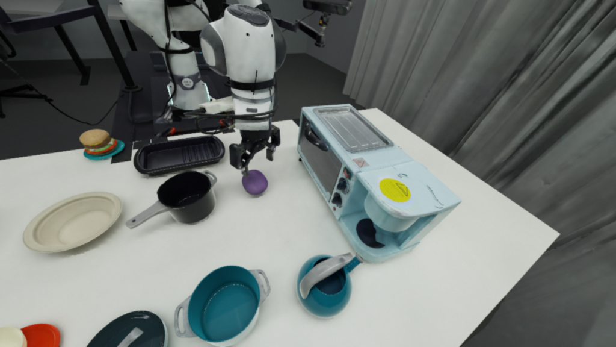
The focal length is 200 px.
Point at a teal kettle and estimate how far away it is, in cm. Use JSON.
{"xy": [327, 279], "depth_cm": 46.2}
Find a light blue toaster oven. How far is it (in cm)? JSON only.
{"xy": [357, 192], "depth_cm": 48.3}
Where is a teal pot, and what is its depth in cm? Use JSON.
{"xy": [210, 310], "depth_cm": 39.2}
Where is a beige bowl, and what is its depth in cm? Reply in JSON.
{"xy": [61, 228], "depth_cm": 46.3}
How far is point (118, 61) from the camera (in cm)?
94.5
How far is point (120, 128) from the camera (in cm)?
81.4
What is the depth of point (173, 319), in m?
0.376
